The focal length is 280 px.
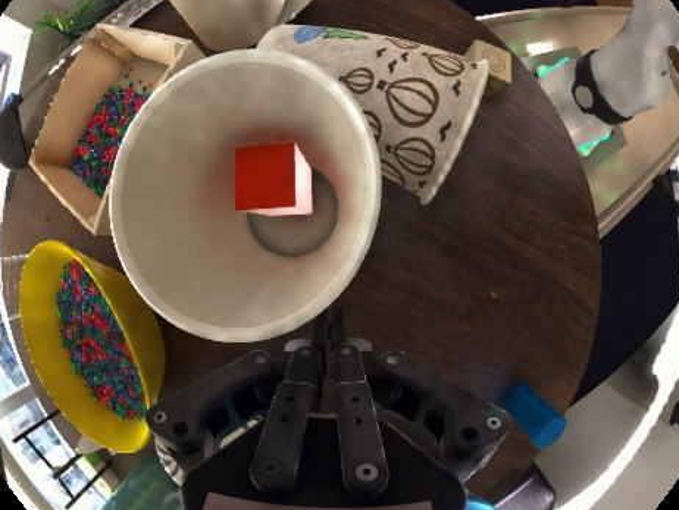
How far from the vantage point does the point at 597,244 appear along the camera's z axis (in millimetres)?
180

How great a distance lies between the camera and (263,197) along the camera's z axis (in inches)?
4.61

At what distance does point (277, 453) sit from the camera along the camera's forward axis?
0.06 m

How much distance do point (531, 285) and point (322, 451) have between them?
196 mm

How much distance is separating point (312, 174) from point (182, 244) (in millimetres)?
96

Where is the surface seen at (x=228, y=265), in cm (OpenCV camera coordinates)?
(-5.3, 0.5, 12.8)

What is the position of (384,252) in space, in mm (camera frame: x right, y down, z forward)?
(30, -2, 186)

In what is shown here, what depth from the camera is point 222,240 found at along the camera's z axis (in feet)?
0.46

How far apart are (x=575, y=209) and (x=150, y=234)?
286 mm

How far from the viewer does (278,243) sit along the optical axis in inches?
7.06

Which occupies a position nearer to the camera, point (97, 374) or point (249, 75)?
point (249, 75)

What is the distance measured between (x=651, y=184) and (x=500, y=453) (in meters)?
0.72

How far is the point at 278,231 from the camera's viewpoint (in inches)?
7.04

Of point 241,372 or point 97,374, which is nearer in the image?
point 241,372

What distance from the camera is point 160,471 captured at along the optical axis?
18.6 centimetres

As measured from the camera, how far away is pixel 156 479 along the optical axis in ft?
0.57

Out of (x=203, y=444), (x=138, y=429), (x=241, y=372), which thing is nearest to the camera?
(x=203, y=444)
